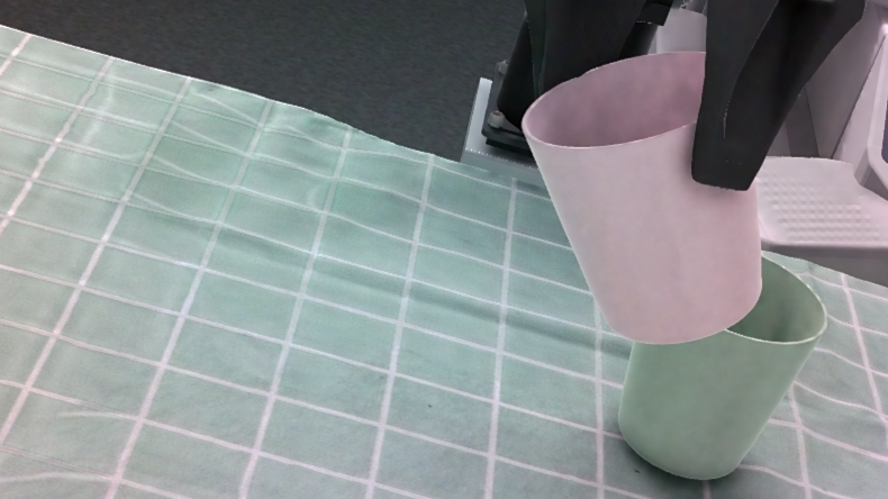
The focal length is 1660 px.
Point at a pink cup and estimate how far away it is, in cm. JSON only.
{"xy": [651, 223], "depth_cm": 54.1}
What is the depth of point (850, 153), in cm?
114.3
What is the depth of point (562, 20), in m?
0.586
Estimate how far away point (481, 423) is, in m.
0.715
